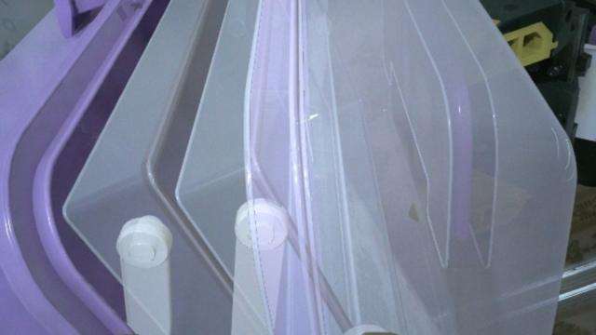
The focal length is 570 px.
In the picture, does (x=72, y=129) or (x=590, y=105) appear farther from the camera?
(x=590, y=105)

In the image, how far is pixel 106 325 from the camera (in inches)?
4.35

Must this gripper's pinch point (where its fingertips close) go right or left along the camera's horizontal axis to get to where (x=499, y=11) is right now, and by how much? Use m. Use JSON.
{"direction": "right", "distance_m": 0.092}

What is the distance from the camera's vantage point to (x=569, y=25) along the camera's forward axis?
256 mm

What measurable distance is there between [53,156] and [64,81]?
0.082 ft

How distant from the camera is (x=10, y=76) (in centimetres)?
18.0

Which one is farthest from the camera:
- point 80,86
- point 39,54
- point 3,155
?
point 39,54

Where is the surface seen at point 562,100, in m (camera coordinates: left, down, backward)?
(-0.131, -0.033, -0.282)

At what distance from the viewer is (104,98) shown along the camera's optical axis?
27.8 cm

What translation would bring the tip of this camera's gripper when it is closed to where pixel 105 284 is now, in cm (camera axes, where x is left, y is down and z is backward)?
(7.1, 1.6, -13.8)

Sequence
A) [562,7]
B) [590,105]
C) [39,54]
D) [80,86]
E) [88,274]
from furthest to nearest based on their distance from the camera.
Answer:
[590,105] > [562,7] > [88,274] > [39,54] > [80,86]

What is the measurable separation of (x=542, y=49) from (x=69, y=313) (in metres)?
0.223

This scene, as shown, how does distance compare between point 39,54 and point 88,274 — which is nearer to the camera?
point 39,54

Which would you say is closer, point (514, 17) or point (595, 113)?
point (514, 17)

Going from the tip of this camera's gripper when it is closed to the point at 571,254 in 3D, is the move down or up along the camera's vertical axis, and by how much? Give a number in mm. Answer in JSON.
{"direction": "down", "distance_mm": 99}

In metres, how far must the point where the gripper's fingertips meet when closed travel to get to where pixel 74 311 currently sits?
0.036

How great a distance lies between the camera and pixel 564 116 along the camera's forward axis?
0.286 metres

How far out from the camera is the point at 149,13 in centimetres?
33.5

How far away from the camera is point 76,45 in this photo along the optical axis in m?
0.140

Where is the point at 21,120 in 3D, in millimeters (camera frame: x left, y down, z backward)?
(53, -9, -110)

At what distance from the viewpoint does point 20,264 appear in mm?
96

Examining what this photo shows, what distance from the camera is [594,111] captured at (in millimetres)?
296

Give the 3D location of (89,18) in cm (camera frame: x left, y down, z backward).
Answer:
(7.2, -5.2, -19.7)

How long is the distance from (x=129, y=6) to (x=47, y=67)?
0.030m

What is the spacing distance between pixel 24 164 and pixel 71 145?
0.143m

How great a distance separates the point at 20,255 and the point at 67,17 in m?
0.110
